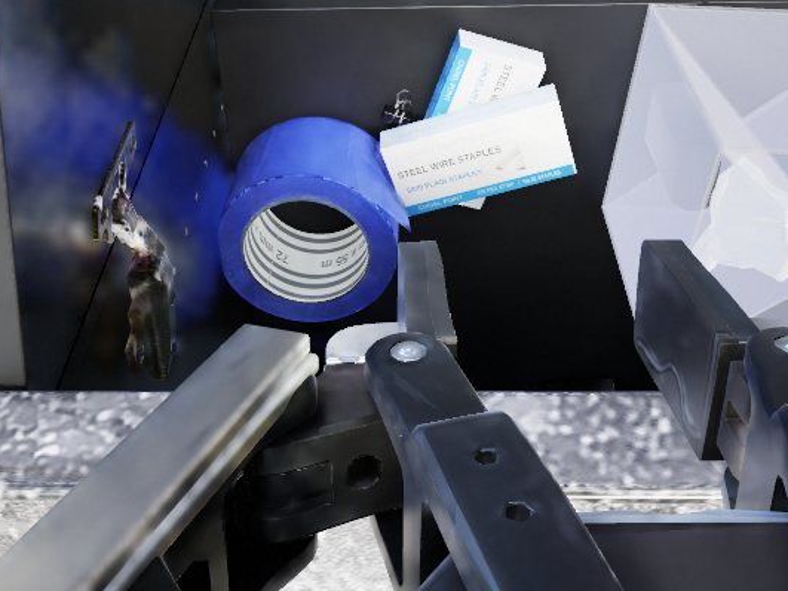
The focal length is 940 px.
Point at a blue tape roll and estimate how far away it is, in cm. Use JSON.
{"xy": [340, 268], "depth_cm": 63.2}
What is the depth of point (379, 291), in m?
0.60
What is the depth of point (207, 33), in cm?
57.2
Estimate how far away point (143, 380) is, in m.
0.43
